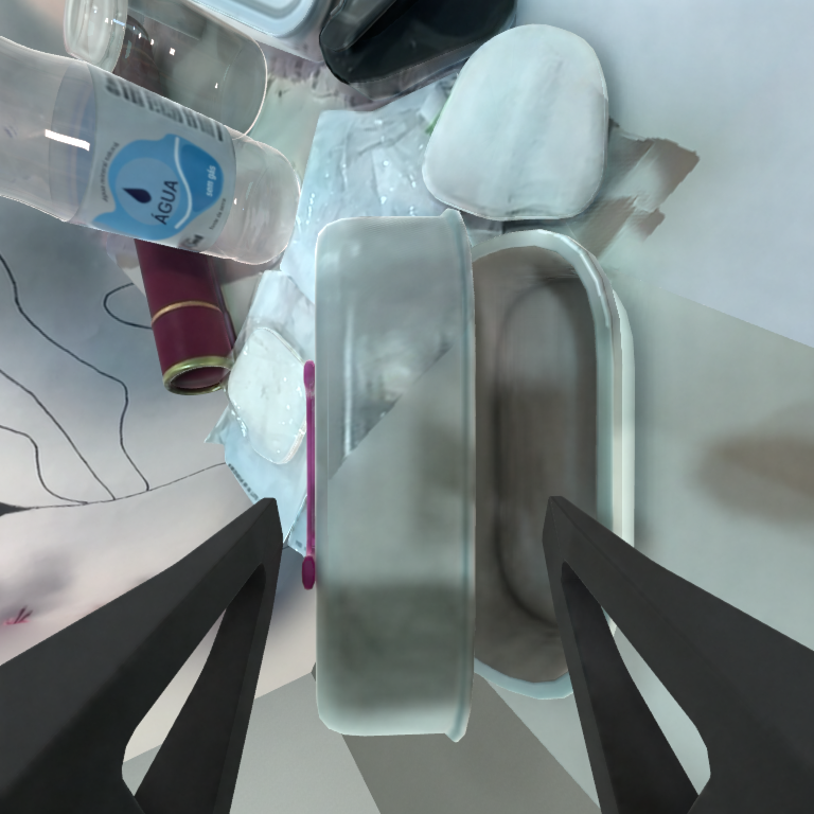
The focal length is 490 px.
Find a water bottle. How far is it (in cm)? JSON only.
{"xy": [247, 198], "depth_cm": 25.6}
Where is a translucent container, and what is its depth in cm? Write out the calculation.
Location: (424, 363)
Opposite edges: (467, 726), (469, 249)
Size in pixels = √((469 − 467)² + (726 − 249)²) = 477 px
Real size ≈ 11.2 cm
Depth = focal length × real size ÷ size in pixels = 490 × 11.2 ÷ 477 = 11.5 cm
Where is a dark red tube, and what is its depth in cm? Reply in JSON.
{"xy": [188, 282], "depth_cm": 32.1}
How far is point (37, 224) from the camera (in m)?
0.51
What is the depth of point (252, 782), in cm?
119.4
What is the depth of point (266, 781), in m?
1.21
